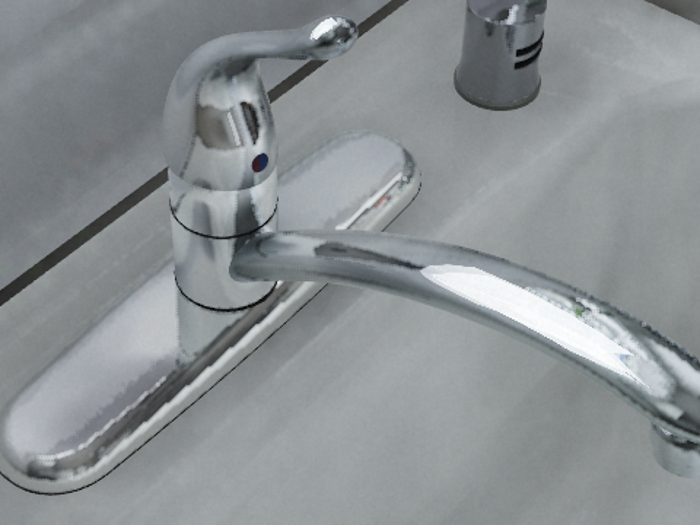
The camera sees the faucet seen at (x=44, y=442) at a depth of 23 in.
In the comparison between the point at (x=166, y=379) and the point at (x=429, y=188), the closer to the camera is the point at (x=166, y=379).
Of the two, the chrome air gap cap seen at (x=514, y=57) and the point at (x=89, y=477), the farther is the chrome air gap cap seen at (x=514, y=57).
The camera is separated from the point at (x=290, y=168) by 28 in.
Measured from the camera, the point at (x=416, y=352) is 27 in away.
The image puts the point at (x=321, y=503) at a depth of 27 in.
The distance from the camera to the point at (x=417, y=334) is 27 in.
